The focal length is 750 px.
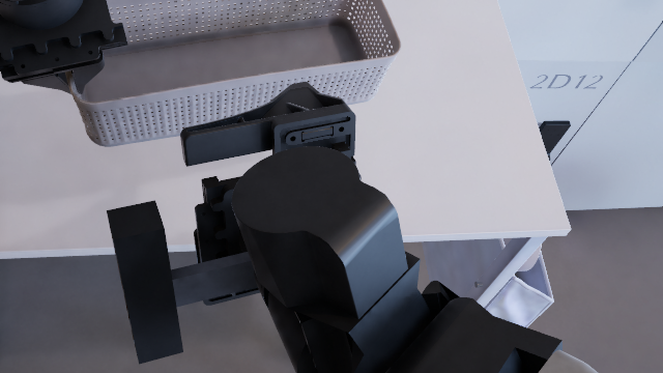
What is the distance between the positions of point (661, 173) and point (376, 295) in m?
1.446

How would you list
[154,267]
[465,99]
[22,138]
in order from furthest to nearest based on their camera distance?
[465,99] > [22,138] > [154,267]

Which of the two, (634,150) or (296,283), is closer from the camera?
(296,283)

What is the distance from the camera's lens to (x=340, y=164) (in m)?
0.332

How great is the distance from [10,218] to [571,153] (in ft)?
3.626

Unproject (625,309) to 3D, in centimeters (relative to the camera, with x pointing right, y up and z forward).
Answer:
(63.0, -26.3, 161.3)

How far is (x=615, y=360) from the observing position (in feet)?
5.075

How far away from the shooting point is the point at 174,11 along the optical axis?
583 mm

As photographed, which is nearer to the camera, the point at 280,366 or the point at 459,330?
the point at 459,330

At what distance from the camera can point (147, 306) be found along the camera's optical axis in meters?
0.398

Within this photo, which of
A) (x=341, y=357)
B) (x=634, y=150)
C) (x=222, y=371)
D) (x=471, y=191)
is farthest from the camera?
(x=634, y=150)

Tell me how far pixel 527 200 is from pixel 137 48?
0.419m

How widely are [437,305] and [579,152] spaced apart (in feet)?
3.915

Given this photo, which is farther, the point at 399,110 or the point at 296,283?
the point at 399,110

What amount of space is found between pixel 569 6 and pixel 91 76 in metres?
0.802

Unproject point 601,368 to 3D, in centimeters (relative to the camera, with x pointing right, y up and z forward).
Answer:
(55.0, -37.1, 153.2)

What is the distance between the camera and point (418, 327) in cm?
36.3

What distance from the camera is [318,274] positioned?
320 millimetres

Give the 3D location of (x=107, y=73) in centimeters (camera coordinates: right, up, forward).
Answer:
(-17.5, 8.8, 58.5)

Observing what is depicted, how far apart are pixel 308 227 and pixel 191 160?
0.461 ft

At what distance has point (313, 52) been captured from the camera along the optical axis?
63.1cm

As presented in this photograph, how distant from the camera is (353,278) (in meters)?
0.307

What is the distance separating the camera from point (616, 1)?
109.9 centimetres
